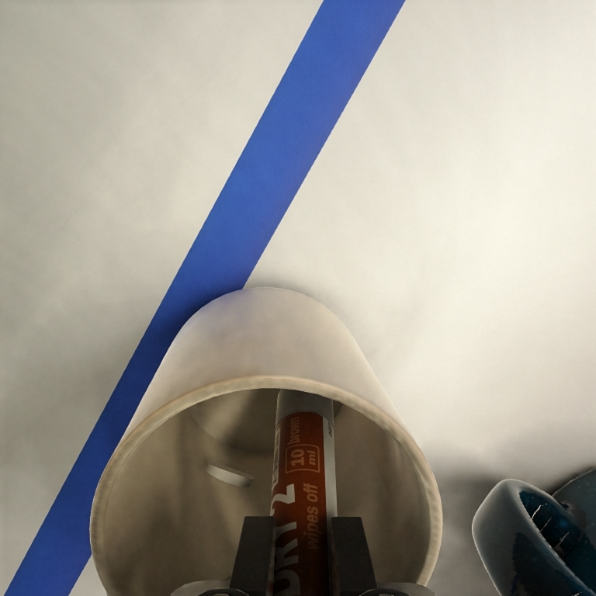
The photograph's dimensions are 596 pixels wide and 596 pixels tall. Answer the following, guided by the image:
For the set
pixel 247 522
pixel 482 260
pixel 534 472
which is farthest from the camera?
pixel 534 472

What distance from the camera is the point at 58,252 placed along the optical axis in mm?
239

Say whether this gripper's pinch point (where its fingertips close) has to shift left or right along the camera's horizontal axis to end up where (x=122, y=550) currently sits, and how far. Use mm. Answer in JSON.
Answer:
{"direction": "left", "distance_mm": 45}

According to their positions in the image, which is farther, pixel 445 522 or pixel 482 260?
pixel 445 522

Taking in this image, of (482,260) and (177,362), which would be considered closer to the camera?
(177,362)

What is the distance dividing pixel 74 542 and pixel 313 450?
147 mm

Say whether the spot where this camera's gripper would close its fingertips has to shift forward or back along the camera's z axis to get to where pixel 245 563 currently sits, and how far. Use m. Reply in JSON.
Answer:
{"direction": "back", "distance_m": 0.026}

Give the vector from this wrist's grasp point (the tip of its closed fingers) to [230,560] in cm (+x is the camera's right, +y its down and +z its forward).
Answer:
(-2.2, 1.6, 4.0)

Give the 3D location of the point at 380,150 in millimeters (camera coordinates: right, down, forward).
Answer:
(29, -52, 232)

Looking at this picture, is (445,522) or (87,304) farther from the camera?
(445,522)

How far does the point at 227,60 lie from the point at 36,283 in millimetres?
107

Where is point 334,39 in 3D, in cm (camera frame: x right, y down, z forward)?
(1.3, -8.8, 22.2)

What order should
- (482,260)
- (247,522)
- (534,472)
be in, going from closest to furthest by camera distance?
(247,522) < (482,260) < (534,472)

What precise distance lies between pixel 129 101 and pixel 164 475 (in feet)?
0.416

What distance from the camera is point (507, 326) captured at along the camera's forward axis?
25.0 centimetres

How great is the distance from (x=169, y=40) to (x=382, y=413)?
0.489 ft

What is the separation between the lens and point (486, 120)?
230mm

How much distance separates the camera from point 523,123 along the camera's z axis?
231mm

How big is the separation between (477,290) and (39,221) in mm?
163

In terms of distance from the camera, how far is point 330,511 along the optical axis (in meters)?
0.164

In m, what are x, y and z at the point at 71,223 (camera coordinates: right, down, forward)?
(-0.082, -0.027, 0.237)

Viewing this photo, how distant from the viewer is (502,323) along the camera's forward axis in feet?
0.821

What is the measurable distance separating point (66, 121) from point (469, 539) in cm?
22.8

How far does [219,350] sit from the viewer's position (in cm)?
16.7

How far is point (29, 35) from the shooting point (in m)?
0.220

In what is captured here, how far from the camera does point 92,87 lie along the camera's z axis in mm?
225

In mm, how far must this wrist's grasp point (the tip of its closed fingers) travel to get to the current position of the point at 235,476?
81
